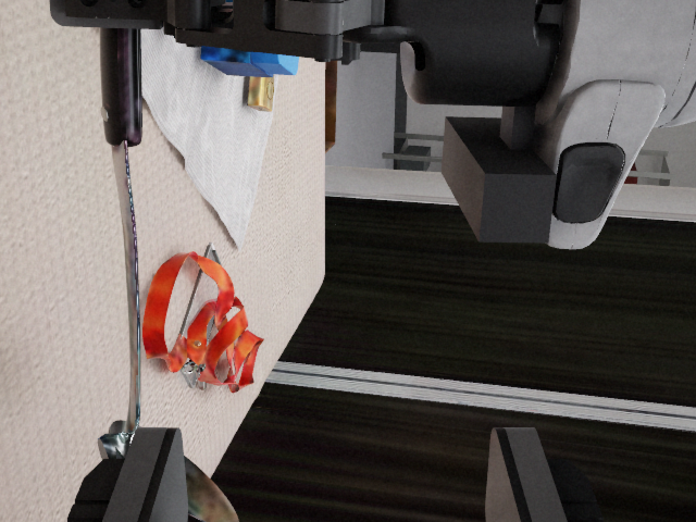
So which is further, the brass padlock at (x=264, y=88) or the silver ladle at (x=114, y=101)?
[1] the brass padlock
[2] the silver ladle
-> [1] the brass padlock
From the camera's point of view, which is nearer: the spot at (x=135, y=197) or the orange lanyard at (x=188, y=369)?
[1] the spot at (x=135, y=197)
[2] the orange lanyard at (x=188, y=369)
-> [1] the spot at (x=135, y=197)
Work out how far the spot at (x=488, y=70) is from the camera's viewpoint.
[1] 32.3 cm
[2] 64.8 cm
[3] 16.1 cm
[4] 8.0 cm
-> [1] 32.3 cm
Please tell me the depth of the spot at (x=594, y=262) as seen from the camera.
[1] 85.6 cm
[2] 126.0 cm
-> [2] 126.0 cm
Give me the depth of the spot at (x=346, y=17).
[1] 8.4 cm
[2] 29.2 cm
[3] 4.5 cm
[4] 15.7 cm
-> [2] 29.2 cm
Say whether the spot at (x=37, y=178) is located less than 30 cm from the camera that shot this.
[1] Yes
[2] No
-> [2] No
